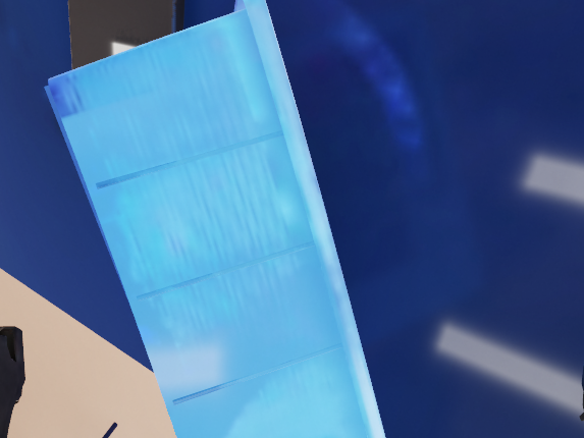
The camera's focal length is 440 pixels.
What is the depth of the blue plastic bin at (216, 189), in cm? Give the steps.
True size ≈ 5.0 cm
Edges: (116, 269), (324, 208)
Size in the image = √((324 − 116)² + (269 − 208)²) = 217 px
Distance = focal length × true size / size in the image = 440 × 5.0 / 217 = 10.1 cm
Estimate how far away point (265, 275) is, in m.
0.11
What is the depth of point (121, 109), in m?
0.10
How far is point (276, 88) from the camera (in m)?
0.10
